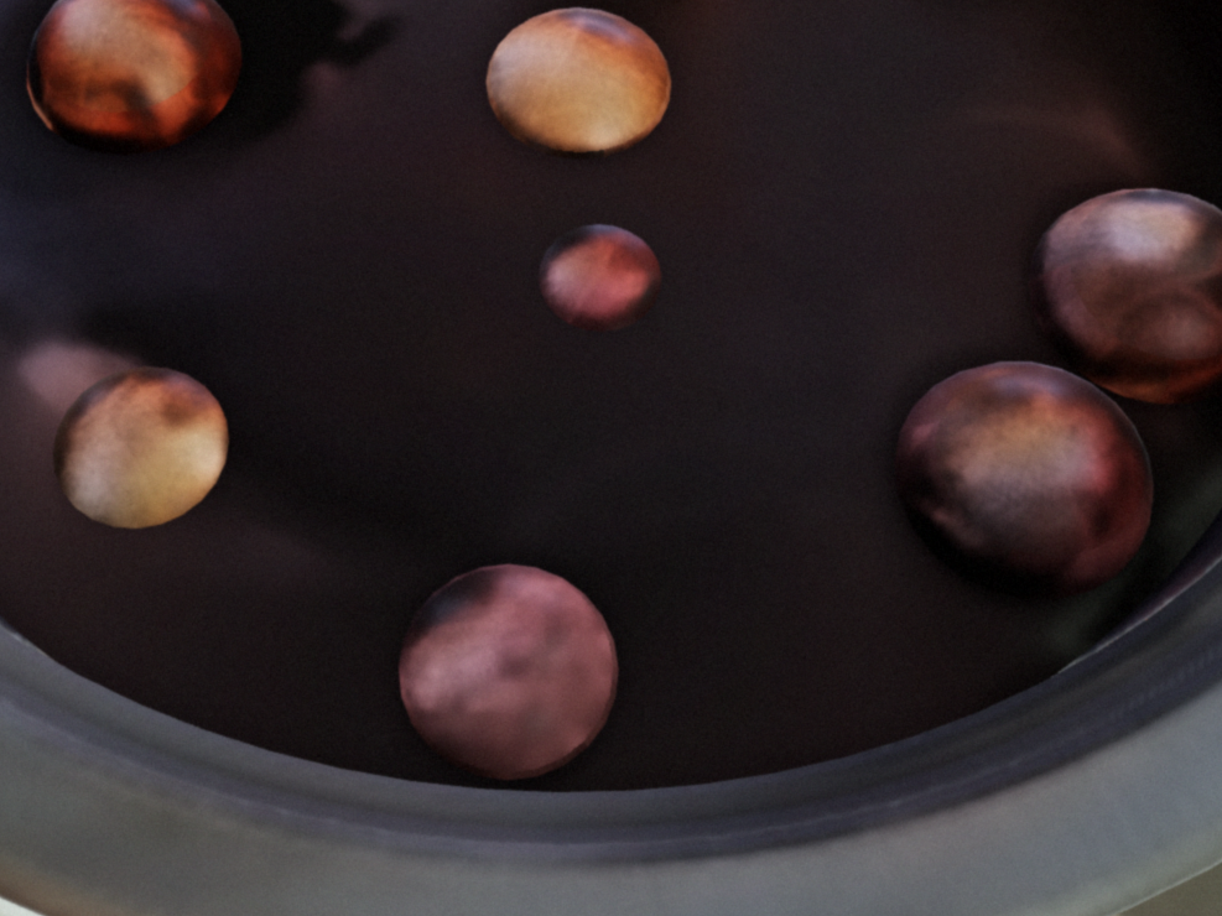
How wide do my fingers need to spread to hold the egg near (619, 86)? Report lengths in centimeters.
3.8
What's the distance from my viewpoint to the egg near (619, 86)? Report lengths in centimeters.
28.8
